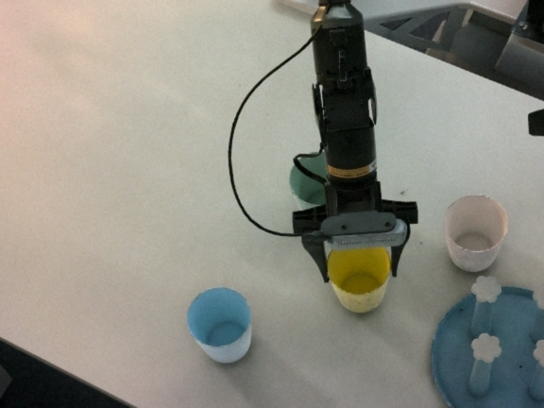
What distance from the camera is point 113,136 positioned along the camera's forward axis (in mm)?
1701

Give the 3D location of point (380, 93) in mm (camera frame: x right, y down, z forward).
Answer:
(143, -145, 1691)

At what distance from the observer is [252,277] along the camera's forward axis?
62.65 inches

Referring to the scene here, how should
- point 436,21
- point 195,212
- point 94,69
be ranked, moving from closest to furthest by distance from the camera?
point 195,212 < point 94,69 < point 436,21

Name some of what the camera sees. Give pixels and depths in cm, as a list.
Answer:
- blue cup stand [528,352]: 151.2 cm
- pink cup [483,236]: 158.3 cm

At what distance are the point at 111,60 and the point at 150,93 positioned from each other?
0.079 meters

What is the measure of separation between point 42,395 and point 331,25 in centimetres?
123.6

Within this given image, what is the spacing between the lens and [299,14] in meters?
1.759

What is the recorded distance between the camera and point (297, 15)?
1.759 m

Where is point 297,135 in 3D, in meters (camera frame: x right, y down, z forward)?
(0.034, -0.090, 1.675)

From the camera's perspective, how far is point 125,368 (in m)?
1.553

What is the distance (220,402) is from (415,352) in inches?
9.43

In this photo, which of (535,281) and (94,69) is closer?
(535,281)

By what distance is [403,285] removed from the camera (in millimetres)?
1567

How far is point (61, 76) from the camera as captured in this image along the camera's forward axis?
1.750 m

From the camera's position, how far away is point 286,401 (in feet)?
4.973

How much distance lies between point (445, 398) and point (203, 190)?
41.3 centimetres

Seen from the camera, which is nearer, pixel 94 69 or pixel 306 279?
pixel 306 279
